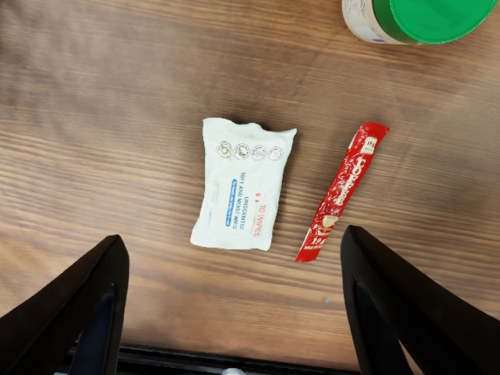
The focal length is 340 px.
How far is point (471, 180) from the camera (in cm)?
32.9
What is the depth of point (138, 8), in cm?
27.3
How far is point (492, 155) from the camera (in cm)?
32.0
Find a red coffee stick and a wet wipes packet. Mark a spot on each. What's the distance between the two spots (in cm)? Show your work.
Red coffee stick: pixel (362, 160), depth: about 30.3 cm
Wet wipes packet: pixel (233, 189), depth: about 29.8 cm
Difference in the image plane: about 11.9 cm
Depth difference = 30.3 - 29.8 = 0.5 cm
Total distance = sqrt(difference in the image plane^2 + depth difference^2) = sqrt(11.9^2 + 0.5^2) = 11.9 cm
